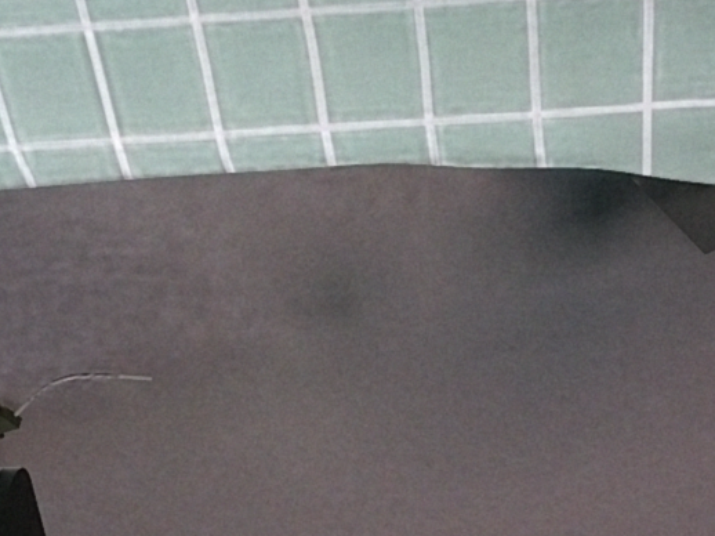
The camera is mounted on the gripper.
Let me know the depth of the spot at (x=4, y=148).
48.7 centimetres
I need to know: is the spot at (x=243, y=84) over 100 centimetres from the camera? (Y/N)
N
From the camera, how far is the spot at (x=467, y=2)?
43.4 centimetres
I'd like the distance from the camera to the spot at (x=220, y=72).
45.9 centimetres
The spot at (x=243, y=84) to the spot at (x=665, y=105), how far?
15.0 centimetres
